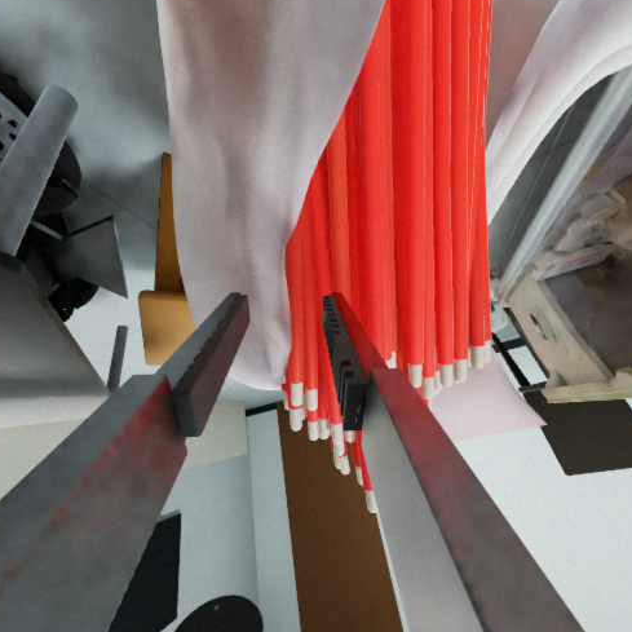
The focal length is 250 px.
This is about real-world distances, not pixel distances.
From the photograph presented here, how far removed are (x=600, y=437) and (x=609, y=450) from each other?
0.058 m

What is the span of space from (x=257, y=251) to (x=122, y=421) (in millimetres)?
74

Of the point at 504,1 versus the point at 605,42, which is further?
the point at 504,1

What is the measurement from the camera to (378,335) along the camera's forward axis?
0.130 meters

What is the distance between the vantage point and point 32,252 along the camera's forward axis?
325mm

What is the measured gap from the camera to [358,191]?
0.137 metres

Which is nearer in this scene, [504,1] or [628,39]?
[628,39]

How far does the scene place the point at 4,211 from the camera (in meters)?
0.143

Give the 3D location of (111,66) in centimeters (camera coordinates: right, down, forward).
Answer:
(-24.4, -29.9, 29.1)

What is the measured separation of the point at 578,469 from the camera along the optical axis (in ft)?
4.046

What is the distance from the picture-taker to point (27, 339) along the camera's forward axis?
193mm

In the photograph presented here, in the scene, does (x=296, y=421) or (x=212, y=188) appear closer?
(x=212, y=188)

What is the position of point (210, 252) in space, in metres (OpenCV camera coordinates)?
(-0.043, -0.026, 0.101)

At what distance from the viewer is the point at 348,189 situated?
0.126 meters

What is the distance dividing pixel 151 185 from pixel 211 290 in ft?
1.473

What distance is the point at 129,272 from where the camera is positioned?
0.605m

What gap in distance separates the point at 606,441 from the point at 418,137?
6.295ft
